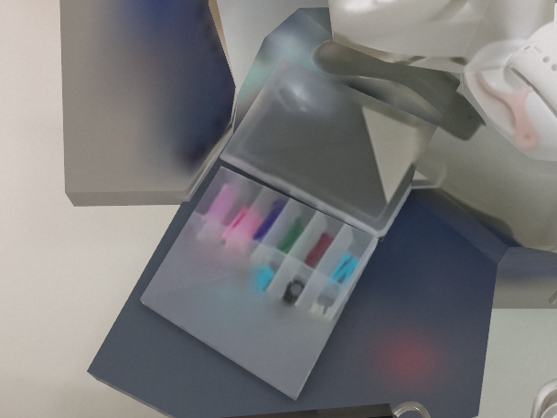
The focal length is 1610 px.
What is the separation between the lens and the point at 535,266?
223.6cm

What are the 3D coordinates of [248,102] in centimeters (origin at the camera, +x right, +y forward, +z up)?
(-4.3, 228.2, 15.0)

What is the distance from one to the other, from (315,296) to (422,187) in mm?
206

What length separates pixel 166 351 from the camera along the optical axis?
2.207m

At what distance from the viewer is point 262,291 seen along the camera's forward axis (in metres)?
2.179

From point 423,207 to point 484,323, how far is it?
0.182 m

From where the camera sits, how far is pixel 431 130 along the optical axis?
2.233 metres

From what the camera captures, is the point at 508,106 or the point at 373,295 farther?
the point at 373,295

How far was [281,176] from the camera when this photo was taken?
2231 mm

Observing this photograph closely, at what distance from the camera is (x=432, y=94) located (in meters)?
2.112

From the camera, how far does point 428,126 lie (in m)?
2.233

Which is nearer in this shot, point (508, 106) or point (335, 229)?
point (508, 106)

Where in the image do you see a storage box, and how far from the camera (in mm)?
(262, 251), 2195 mm

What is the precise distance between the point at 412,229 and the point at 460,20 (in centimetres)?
35.6

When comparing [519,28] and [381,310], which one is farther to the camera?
[381,310]

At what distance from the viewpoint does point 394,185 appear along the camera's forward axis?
221.7cm

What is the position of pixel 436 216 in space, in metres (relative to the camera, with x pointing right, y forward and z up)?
(0.220, 2.240, -0.010)

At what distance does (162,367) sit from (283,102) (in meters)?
0.402
